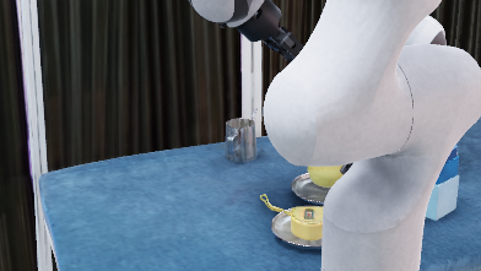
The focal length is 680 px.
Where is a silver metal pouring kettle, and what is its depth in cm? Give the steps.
Pixel: (239, 136)
Edge pixels: (226, 134), (256, 134)
Apparent size = 256 - 226 = 30 px
Actual size ≈ 6.3 cm
Depth = focal length · actual size / apparent size = 680 · 6.3 / 30 = 142.8 cm
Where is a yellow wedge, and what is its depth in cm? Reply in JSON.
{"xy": [309, 223], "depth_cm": 110.3}
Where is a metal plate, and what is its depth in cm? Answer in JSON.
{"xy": [277, 223], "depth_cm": 116.0}
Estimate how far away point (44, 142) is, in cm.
142.7
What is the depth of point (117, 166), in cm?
139.7
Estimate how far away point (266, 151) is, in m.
1.486
